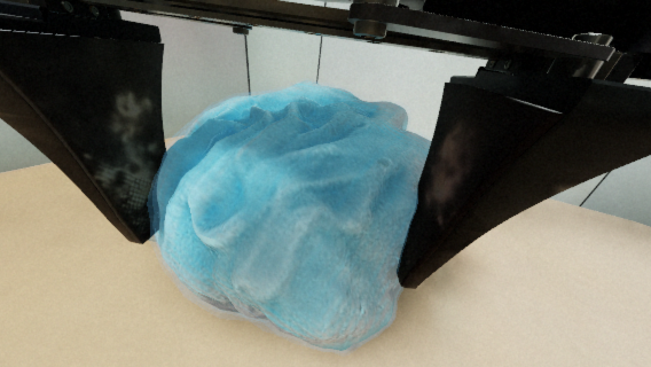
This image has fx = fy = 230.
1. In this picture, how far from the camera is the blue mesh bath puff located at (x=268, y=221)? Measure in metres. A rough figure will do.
about 0.07 m
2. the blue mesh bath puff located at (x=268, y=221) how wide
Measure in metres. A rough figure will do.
about 0.09 m
